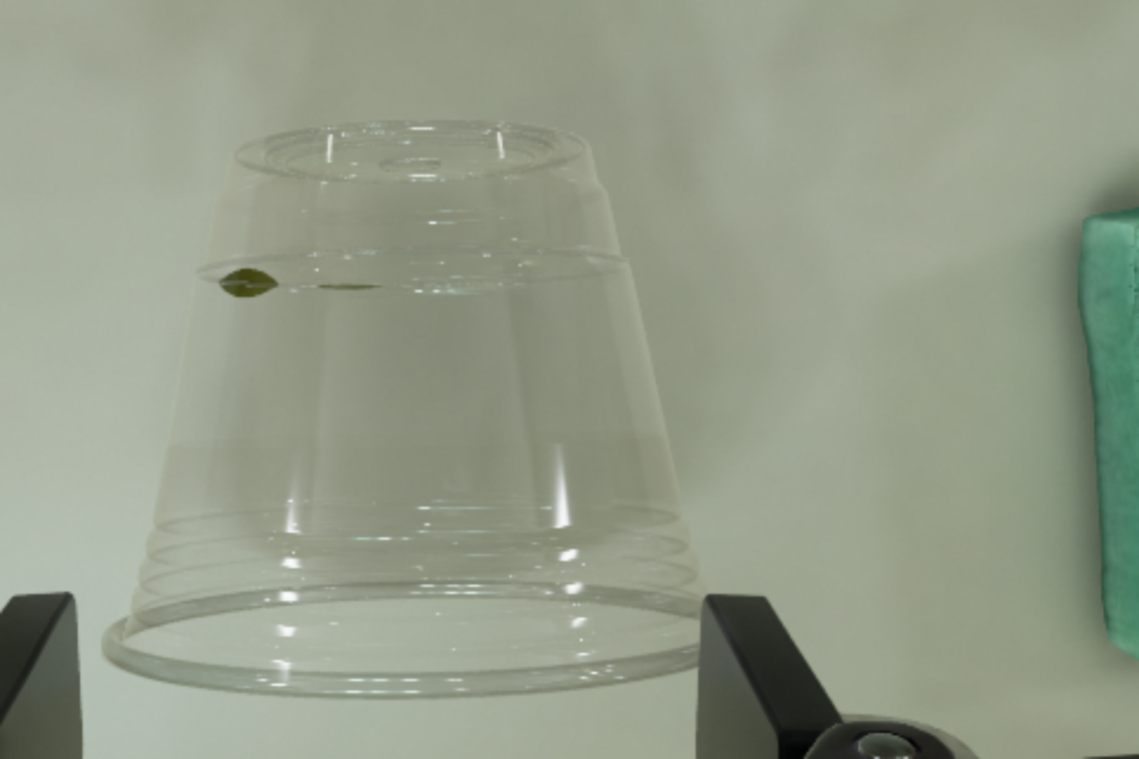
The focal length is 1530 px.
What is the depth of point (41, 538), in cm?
27.8
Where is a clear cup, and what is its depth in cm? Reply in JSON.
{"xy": [461, 375], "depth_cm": 19.7}
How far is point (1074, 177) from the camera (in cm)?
26.5
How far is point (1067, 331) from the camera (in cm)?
27.1
